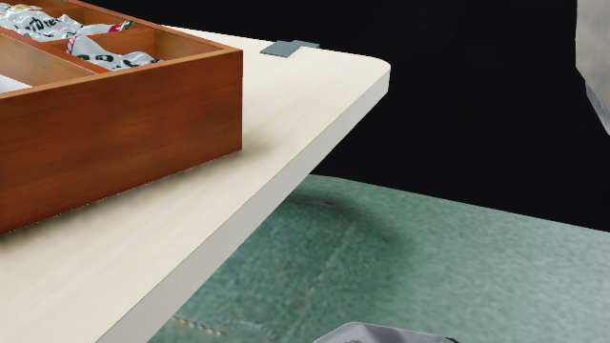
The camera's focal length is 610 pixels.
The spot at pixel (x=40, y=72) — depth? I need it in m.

~0.266 m

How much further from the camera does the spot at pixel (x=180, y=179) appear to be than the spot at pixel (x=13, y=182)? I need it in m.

~0.052 m

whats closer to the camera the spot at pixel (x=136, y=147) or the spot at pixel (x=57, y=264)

The spot at pixel (x=57, y=264)

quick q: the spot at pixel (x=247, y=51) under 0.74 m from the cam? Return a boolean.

True

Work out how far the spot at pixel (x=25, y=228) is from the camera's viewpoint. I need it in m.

~0.224 m

